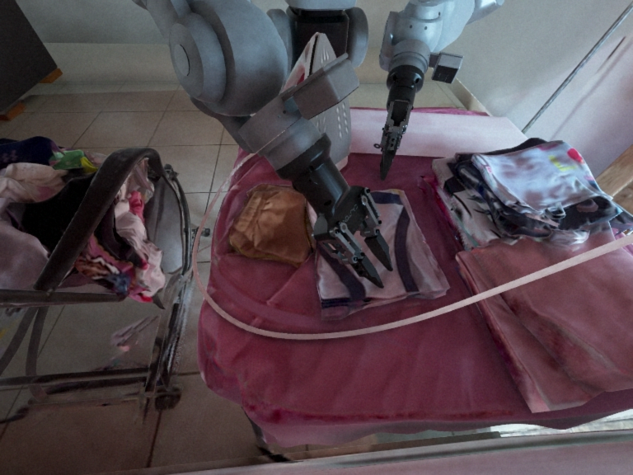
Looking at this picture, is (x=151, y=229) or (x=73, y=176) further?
(x=151, y=229)

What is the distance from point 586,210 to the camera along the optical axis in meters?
0.381

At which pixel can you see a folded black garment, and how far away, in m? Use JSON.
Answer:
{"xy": [609, 210], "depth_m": 0.373}

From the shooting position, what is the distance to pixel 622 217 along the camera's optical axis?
15.73 inches

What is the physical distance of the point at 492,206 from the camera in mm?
396

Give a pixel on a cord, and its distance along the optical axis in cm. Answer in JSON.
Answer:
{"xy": [615, 244], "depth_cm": 19.0}

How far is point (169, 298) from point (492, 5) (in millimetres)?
1198

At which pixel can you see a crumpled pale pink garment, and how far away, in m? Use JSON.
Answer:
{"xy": [133, 225], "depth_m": 0.685}

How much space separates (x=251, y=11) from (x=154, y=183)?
0.706 metres

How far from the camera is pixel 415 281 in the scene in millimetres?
379

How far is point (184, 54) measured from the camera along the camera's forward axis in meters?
0.219

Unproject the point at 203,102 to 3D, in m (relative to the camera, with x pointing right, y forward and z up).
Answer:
(-0.111, 0.266, 0.133)

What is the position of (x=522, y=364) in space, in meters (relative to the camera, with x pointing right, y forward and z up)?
(0.226, 0.295, -0.138)

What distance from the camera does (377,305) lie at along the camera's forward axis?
0.362 m

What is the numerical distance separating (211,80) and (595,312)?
44.0 cm

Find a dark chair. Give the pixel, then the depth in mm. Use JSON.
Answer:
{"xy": [105, 185], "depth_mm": 564}

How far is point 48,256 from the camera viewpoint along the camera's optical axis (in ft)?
1.633

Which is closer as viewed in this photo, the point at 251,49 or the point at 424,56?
the point at 251,49

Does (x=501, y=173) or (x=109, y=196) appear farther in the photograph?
(x=109, y=196)

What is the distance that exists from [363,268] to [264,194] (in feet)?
0.735

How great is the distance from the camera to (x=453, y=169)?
0.464 meters

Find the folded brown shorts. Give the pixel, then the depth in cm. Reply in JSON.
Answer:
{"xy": [275, 214], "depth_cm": 44.3}

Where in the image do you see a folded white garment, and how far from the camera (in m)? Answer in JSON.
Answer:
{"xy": [550, 178], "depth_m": 0.411}
